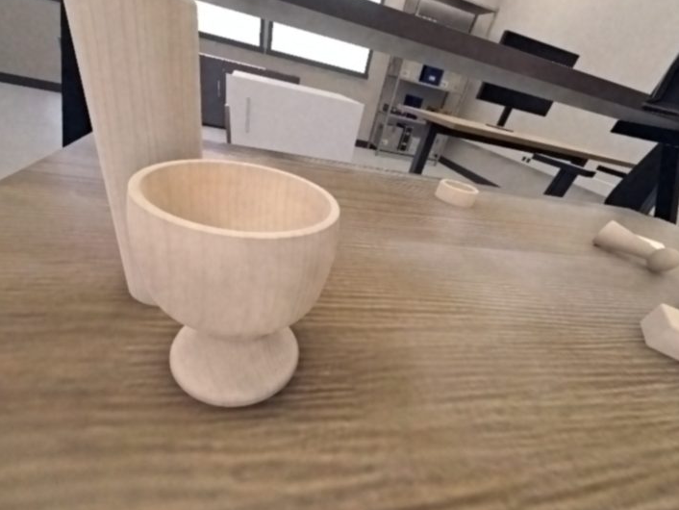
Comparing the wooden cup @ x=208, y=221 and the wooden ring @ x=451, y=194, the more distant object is the wooden ring.
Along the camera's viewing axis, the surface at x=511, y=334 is 14cm out.
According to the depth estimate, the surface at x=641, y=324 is 18cm from the camera.
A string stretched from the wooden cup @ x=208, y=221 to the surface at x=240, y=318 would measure 4cm.
